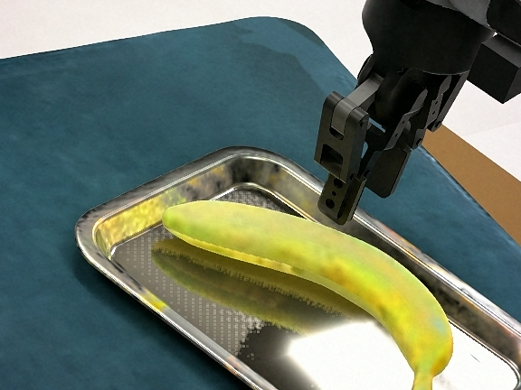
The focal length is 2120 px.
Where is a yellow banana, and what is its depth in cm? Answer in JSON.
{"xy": [224, 220], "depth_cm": 122.3}
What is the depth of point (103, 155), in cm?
129.0
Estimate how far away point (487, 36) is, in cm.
118.8
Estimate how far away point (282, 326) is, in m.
1.209
